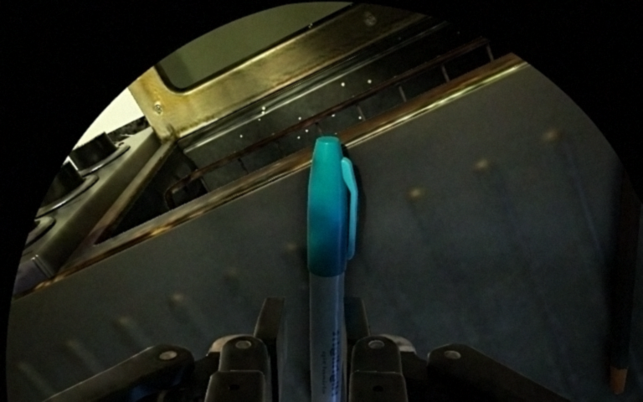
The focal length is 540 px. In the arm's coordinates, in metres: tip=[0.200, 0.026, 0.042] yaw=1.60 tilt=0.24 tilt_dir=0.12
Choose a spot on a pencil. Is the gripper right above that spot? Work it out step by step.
Pencil: pixel (624, 286)
Spot straight below the gripper: (312, 273)
Gap right in the picture ≈ 0.132 m
Gap up in the picture ≈ -0.012 m
Picture right, in the arm's axes = (cos(yaw), sin(yaw)) = (cos(1.60), sin(1.60)) = (-0.029, 1.000)
Picture up, in the arm's axes = (-sin(yaw), cos(yaw)) = (-1.000, -0.029)
Move = gap right × picture right + gap up × picture up = 0.132 × (-0.029, 1.000) + (-0.012) × (-1.000, -0.029) = (0.008, 0.132) m
New position = tip + move = (0.200, 0.026) + (0.008, 0.132) = (0.208, 0.158) m
Distance to move = √(0.008² + 0.132²) = 0.132 m
Lined up (within 0.02 m)? 0.132 ≥ 0.02, so no
